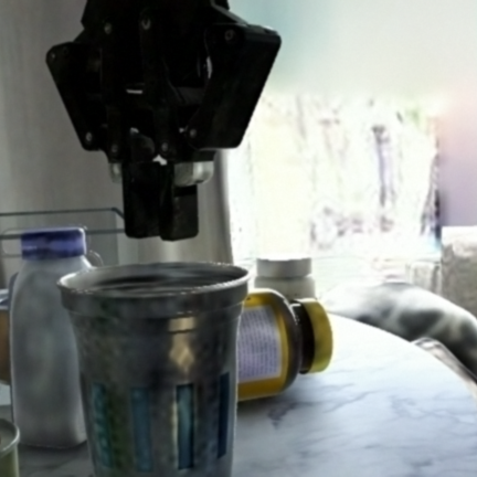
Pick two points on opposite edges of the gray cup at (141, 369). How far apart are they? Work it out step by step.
Physical span ≈ 7.6 cm
Endpoints: (78, 369), (237, 369)
Span in the image = 237 − 78 = 159 px
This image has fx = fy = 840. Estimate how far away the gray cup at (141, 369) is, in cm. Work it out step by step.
Distance from the camera = focal length × physical span ÷ span in the image = 840 × 7.6 ÷ 159 = 40.2 cm
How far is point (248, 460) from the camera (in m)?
0.498
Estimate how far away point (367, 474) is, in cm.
47.2
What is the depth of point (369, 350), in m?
0.755
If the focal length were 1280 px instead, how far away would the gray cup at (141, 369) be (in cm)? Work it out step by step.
Distance from the camera = focal length × physical span ÷ span in the image = 1280 × 7.6 ÷ 159 = 61.2 cm
